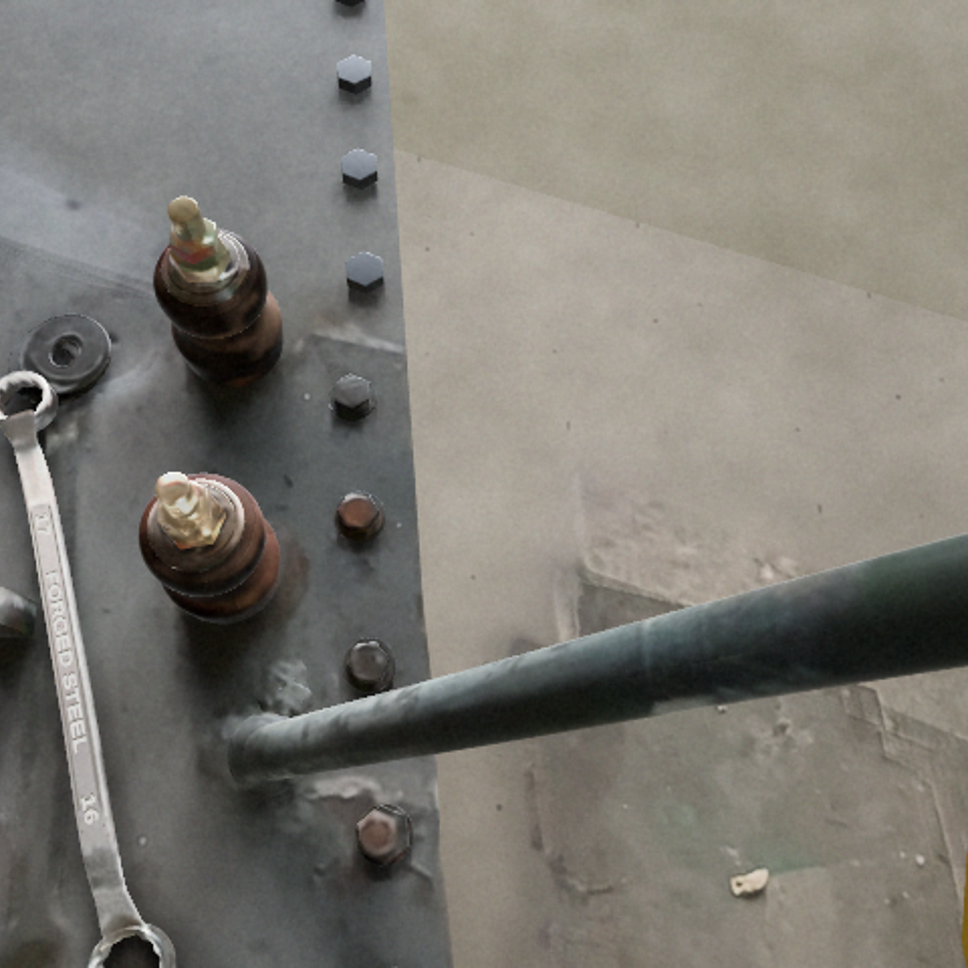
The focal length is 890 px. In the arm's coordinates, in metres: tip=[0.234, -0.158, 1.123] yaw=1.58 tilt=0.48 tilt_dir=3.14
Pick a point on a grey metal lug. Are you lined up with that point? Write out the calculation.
Grey metal lug: pixel (3, 622)
Spot straight below the gripper: (436, 813)
Offset right in the image ≈ -0.177 m
Offset up in the image ≈ 0.076 m
Image right, in the arm's axes = (cos(yaw), sin(yaw)) = (cos(1.58), sin(1.58)) = (-0.009, 1.000)
Image up, in the arm's axes = (-sin(yaw), cos(yaw)) = (-1.000, -0.009)
Move = offset right · image right + offset up · image up = -0.177 · (-0.009, 1.000) + 0.076 · (-1.000, -0.009) = (-0.074, -0.178) m
Target = tip + move = (0.234, -0.158) + (-0.074, -0.178) = (0.160, -0.336) m
Length of the move = √((-0.074)² + (-0.178)²) = 0.193 m
Lined up (within 0.02 m)? 0.193 ≥ 0.02, so no
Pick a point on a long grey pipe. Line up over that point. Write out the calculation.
Long grey pipe: pixel (823, 640)
Spot straight below the gripper: (436, 813)
Offset right in the image ≈ 0.068 m
Offset up in the image ≈ 0.035 m
Image right, in the arm's axes = (cos(yaw), sin(yaw)) = (cos(1.58), sin(1.58)) = (-0.009, 1.000)
Image up, in the arm's axes = (-sin(yaw), cos(yaw)) = (-1.000, -0.009)
Move = offset right · image right + offset up · image up = 0.068 · (-0.009, 1.000) + 0.035 · (-1.000, -0.009) = (-0.036, 0.068) m
Target = tip + move = (0.234, -0.158) + (-0.036, 0.068) = (0.198, -0.090) m
Length of the move = √((-0.036)² + 0.068²) = 0.077 m
Lined up already (within 0.02 m)? 0.077 ≥ 0.02, so no
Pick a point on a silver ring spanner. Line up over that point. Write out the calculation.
Silver ring spanner: pixel (126, 924)
Spot straight below the gripper: (436, 813)
Offset right in the image ≈ -0.119 m
Offset up in the image ≈ -0.036 m
Image right, in the arm's axes = (cos(yaw), sin(yaw)) = (cos(1.58), sin(1.58)) = (-0.009, 1.000)
Image up, in the arm's axes = (-sin(yaw), cos(yaw)) = (-1.000, -0.009)
Move = offset right · image right + offset up · image up = -0.119 · (-0.009, 1.000) + (-0.036) · (-1.000, -0.009) = (0.037, -0.119) m
Target = tip + move = (0.234, -0.158) + (0.037, -0.119) = (0.271, -0.277) m
Length of the move = √(0.037² + (-0.119)²) = 0.125 m
Lined up already (within 0.02 m)? 0.125 ≥ 0.02, so no
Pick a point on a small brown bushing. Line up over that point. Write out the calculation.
Small brown bushing: pixel (234, 347)
Spot straight below the gripper: (436, 813)
Offset right in the image ≈ -0.093 m
Offset up in the image ≈ 0.198 m
Image right, in the arm's axes = (cos(yaw), sin(yaw)) = (cos(1.58), sin(1.58)) = (-0.009, 1.000)
Image up, in the arm's axes = (-sin(yaw), cos(yaw)) = (-1.000, -0.009)
Move = offset right · image right + offset up · image up = -0.093 · (-0.009, 1.000) + 0.198 · (-1.000, -0.009) = (-0.197, -0.095) m
Target = tip + move = (0.234, -0.158) + (-0.197, -0.095) = (0.037, -0.253) m
Length of the move = √((-0.197)² + (-0.095)²) = 0.219 m
Lined up already (within 0.02 m)? 0.219 ≥ 0.02, so no
